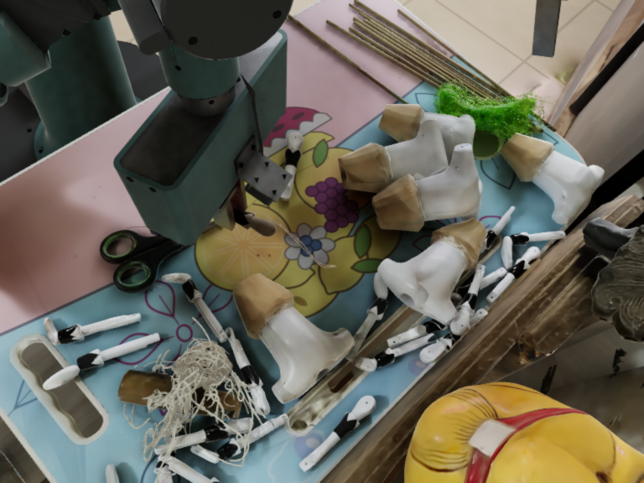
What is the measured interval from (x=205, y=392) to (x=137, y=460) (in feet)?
0.24

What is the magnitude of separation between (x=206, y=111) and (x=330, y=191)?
228 mm

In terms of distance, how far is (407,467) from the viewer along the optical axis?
0.40m

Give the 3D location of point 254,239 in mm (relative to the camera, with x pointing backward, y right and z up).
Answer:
(-534, -64, 2)

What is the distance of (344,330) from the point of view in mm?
475

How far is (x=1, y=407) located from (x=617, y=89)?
1.10 meters

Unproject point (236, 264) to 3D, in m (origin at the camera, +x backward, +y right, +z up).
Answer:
(-0.520, -0.079, -0.021)

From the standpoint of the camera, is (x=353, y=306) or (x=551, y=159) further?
(x=551, y=159)

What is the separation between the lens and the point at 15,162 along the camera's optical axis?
1100mm

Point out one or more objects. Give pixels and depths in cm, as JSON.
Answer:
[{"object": "white puppet torso", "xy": [294, 357], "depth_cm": 45.0}]

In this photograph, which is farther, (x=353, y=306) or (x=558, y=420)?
(x=353, y=306)

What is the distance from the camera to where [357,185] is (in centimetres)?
55.0

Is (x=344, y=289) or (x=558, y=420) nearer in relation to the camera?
(x=558, y=420)

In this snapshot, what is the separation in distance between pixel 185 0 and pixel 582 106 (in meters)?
1.31

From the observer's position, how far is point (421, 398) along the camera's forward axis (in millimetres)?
441

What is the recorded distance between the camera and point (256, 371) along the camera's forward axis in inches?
18.84

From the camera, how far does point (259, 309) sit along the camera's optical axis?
467 millimetres

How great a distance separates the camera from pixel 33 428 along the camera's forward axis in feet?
1.44
